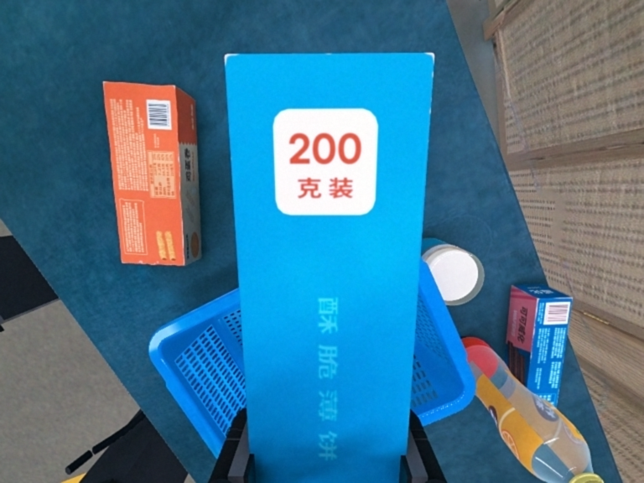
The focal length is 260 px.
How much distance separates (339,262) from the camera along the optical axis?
0.077 metres

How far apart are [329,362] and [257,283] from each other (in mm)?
34

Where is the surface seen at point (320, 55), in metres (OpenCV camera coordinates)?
(0.000, -0.048, 0.067)

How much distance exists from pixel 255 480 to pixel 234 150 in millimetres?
111

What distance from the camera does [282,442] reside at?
89mm

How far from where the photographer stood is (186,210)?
0.355m

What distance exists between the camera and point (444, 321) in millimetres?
313

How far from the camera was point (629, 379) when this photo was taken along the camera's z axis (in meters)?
0.933

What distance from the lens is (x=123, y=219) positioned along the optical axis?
13.58 inches

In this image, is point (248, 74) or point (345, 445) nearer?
point (248, 74)

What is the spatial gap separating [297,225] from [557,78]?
3.581 feet

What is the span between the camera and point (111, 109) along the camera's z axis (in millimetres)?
319

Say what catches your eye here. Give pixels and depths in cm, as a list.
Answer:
- blue basket (184, 329): 31.5 cm
- drink bottle (537, 433): 27.0 cm
- blue box (366, 146): 7.1 cm
- orange box (142, 132): 32.4 cm

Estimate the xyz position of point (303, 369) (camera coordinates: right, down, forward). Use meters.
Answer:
(-0.006, 0.041, 0.084)

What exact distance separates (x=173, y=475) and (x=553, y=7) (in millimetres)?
1554

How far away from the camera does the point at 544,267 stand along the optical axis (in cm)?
94.7

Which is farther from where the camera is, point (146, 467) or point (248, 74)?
point (146, 467)

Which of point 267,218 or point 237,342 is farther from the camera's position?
point 237,342
